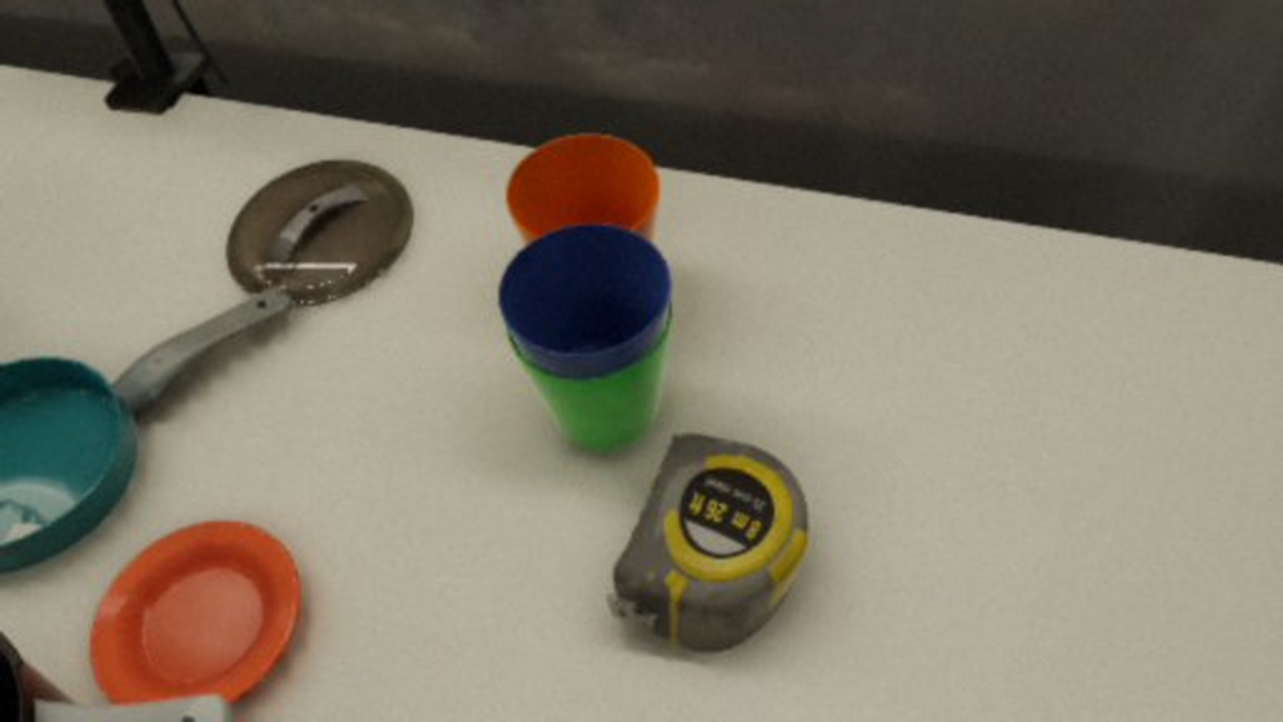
Query: I'm about to grab the blue cup seen at <590, 287>. How wide is it in inches? Leave out the unit.
Result: 3.1
Query: I'm about to grab the tape measure. How wide is it in inches? Leave out the unit.
Result: 2.9
Query: Which is farther away in this picture, the tape measure or the teal frying pan?
Result: teal frying pan
Query: camera to the small orange-red plate distance pls
Give it in inches. Leave out the unit.
Result: 20.2
